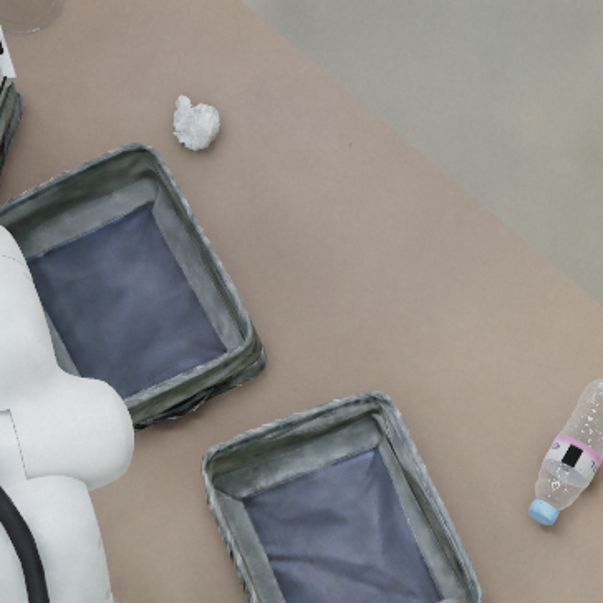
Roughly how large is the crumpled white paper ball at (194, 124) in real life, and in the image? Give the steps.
Actual size ≈ 5.2 cm
Endpoints: (173, 116), (216, 134)
Size in the image = √((216 − 173)² + (134 − 116)²) = 47 px
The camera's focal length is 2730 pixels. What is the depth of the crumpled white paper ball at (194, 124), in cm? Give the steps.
Distance from the camera = focal length × actual size / size in the image = 2730 × 5.2 / 47 = 302.0 cm
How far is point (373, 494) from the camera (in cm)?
293.5
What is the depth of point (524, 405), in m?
2.977
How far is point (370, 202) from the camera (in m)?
3.080
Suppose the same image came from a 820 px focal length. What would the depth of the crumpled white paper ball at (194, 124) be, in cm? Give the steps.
Distance from the camera = focal length × actual size / size in the image = 820 × 5.2 / 47 = 90.7 cm
